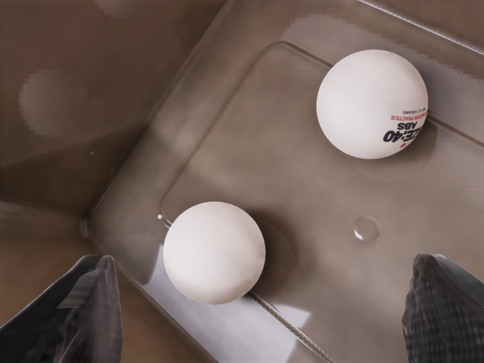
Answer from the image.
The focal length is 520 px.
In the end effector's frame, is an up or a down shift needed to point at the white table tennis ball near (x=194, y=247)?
down
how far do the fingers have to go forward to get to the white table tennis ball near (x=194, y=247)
7.8 cm
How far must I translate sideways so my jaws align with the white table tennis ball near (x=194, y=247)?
2.2 cm left
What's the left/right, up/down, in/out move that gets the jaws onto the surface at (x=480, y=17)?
8.2 cm right, 3.8 cm up, 11.5 cm forward
